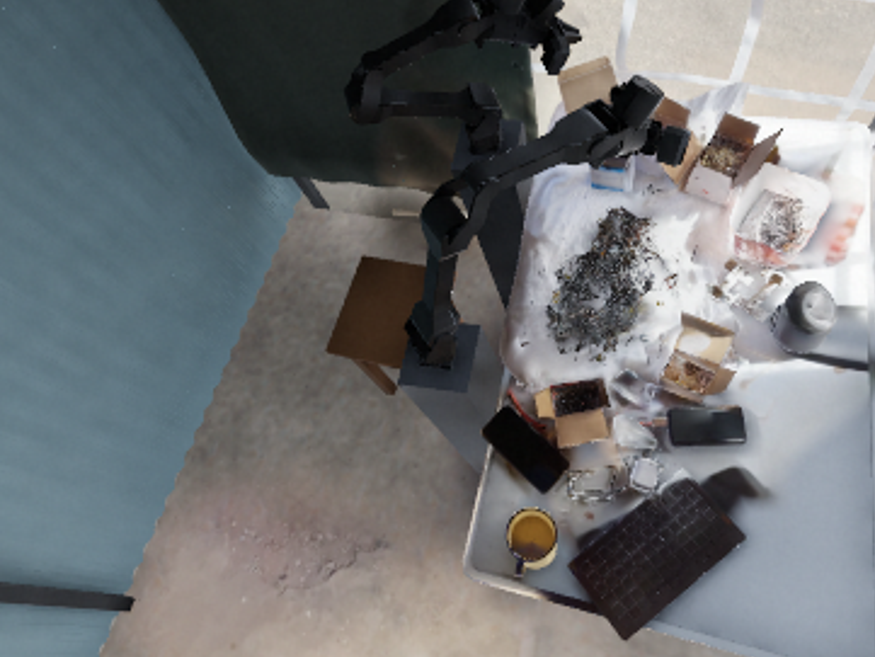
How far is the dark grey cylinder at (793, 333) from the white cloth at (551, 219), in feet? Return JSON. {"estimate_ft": 1.7}
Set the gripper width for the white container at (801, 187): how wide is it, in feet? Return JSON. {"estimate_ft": 0.5}
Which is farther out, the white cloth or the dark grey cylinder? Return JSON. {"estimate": "white cloth"}
